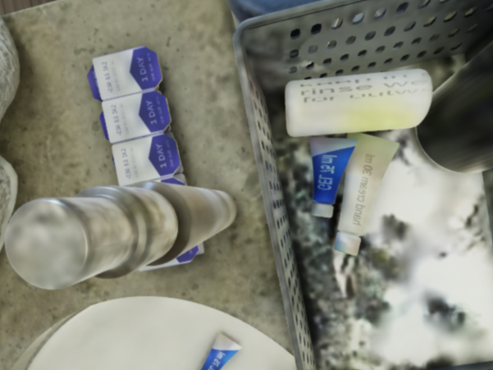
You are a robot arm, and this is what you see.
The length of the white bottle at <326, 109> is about 77 mm.
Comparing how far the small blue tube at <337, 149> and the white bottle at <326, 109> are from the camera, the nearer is the white bottle.
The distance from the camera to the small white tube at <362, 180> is 151 mm.
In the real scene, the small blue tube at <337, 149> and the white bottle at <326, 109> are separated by 30 mm, point to point.
